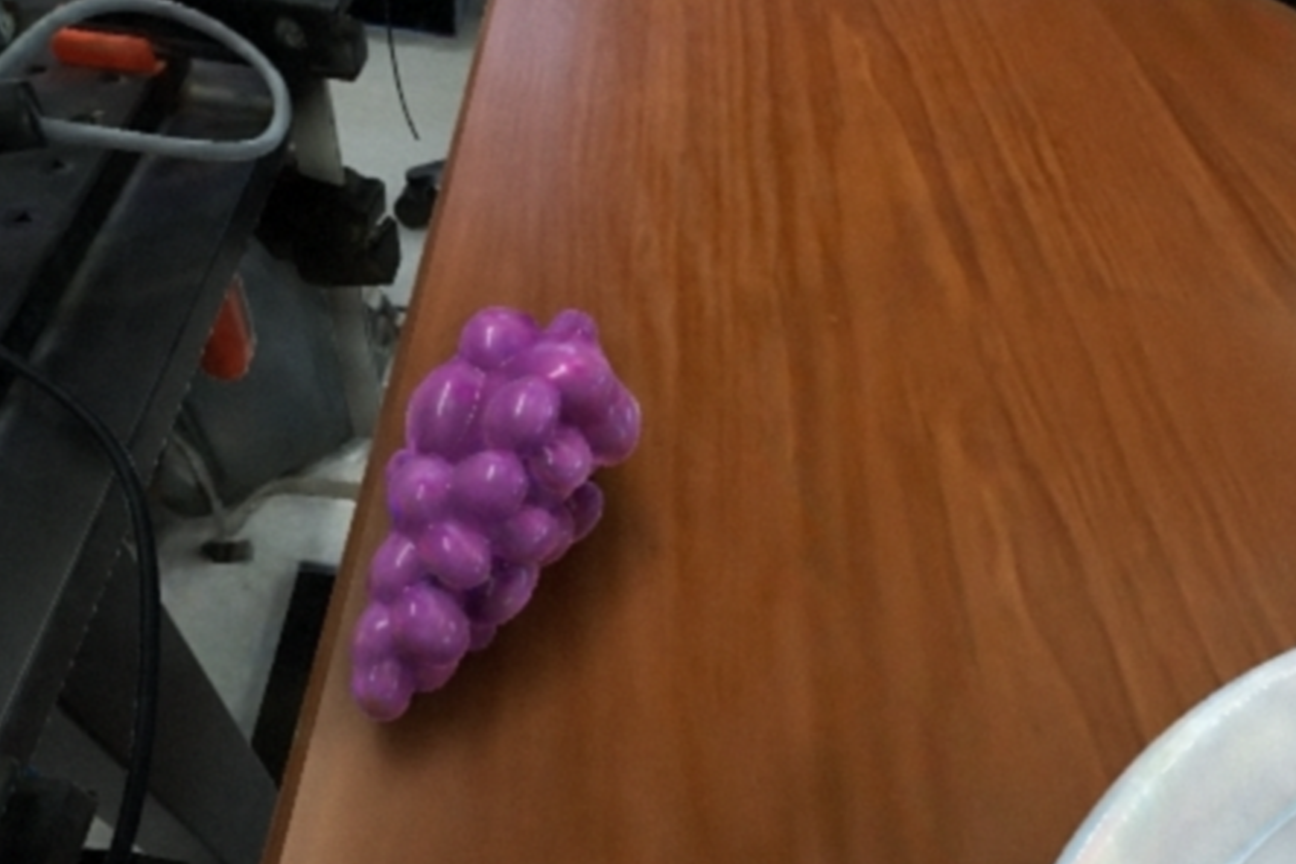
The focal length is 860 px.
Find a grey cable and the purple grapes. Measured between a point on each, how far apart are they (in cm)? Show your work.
Grey cable: pixel (255, 147), depth ≈ 26.6 cm
Purple grapes: pixel (553, 395), depth ≈ 14.4 cm
Gap across the image ≈ 12.9 cm
Depth gap = 26.6 − 14.4 = 12.2 cm
Distance = √(gap across the image² + depth gap²) = √(12.9² + 12.2²) = 17.8 cm
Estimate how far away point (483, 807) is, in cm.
14.2
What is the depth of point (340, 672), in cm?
15.3
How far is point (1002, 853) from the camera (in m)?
0.147
